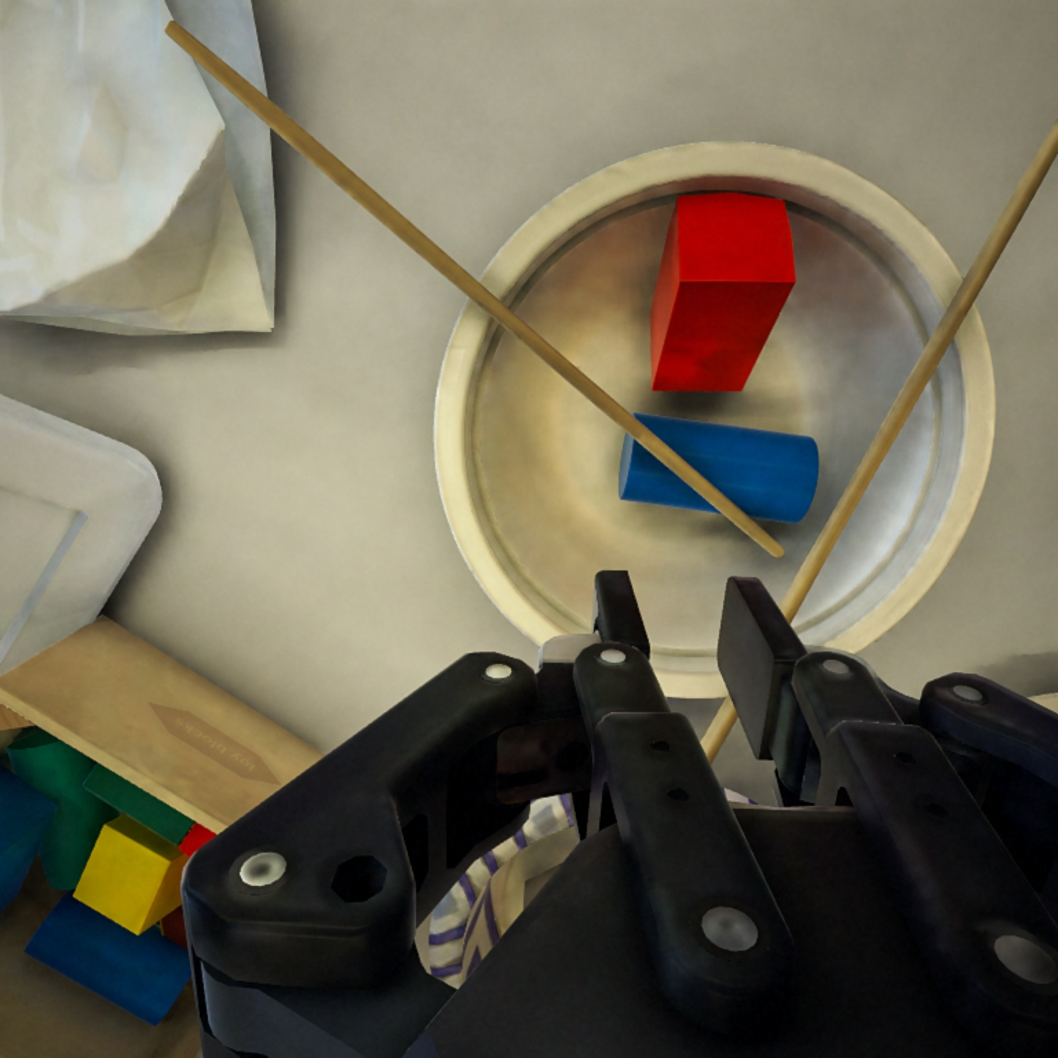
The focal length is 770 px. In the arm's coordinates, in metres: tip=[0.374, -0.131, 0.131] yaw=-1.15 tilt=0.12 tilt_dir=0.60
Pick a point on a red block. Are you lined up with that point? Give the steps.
Red block: pixel (744, 254)
Going straight down, the gripper lands at: (623, 508)
Gap right in the image ≈ 0.018 m
Gap up in the image ≈ 0.080 m
Image right, in the arm's axes = (cos(yaw), sin(yaw)) = (cos(-1.15), sin(-1.15)) = (0.408, -0.913)
Image up, in the arm's axes = (-sin(yaw), cos(yaw)) = (0.913, 0.408)
Move = gap right × image right + gap up × image up = 0.018 × (0.408, -0.913) + 0.080 × (0.913, 0.408) = (0.080, 0.016) m
New position = tip + move = (0.374, -0.131) + (0.080, 0.016) = (0.454, -0.115) m
Length of the move = √(0.080² + 0.016²) = 0.082 m
Lined up (within 0.02 m)? 0.082 ≥ 0.02, so no
